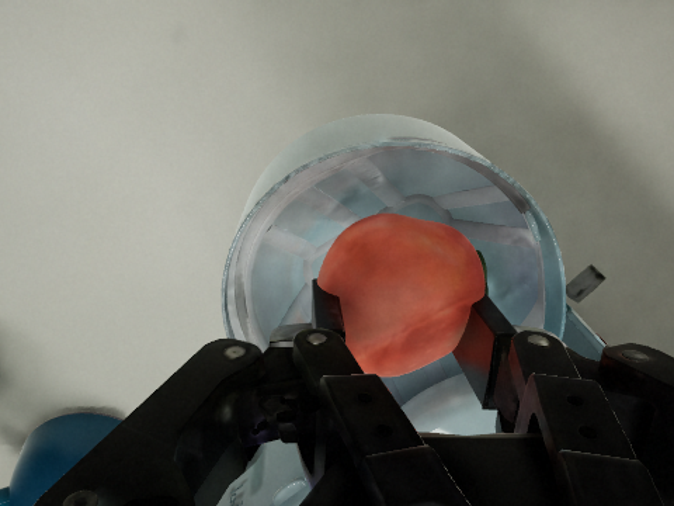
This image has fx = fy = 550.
[request] How far is the spot at (x=520, y=148) away from the red toy fruit at (x=402, y=286)? Measure in cm.
[reply] 25.6
[request] how much behind the spot at (x=216, y=444) is the red toy fruit at (x=402, y=286)
Measure in cm.
[reply] 4.1
[request] How much extra depth does the spot at (x=617, y=23) have over the spot at (x=511, y=211)? Measure in cm.
[reply] 14.6
[request] what is distance of the spot at (x=626, y=454) to the camera
Measure in cm.
[reply] 8.8
